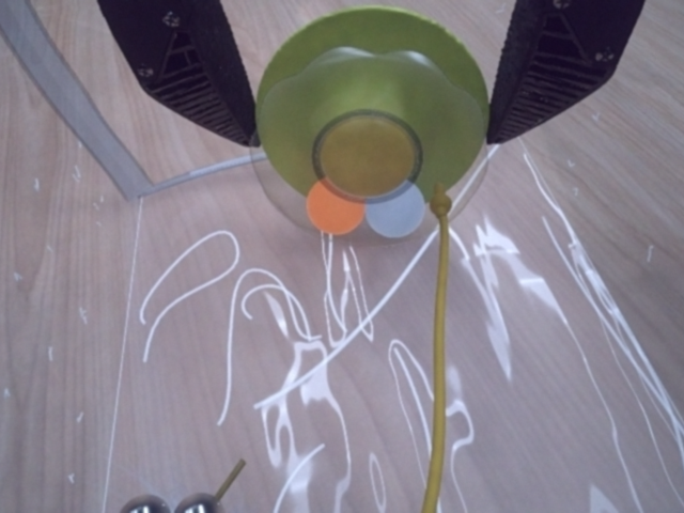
Could you estimate how far the yellow-green cat toy at pixel (369,88) is from the camera?
Roughly 0.166 metres
I need to know: is the spot at (540,60) nearer the camera than the spot at (410,166) is? Yes or no?
Yes
How far away from the viewer does the spot at (492,105) sit?
Roughly 0.197 metres
What's the length of the vector from the spot at (398,34) to the yellow-green cat toy at pixel (369,88)?
Roughly 0.029 metres
Along the viewing direction, how far away is the spot at (381,136)?
Roughly 0.178 metres
Compute the depth of the spot at (363,146) in camera coordinates.
Roughly 0.180 metres
What depth does the camera see the spot at (232,44) at?
Roughly 0.184 metres
What's the depth to the spot at (398,34)?
Roughly 0.181 metres
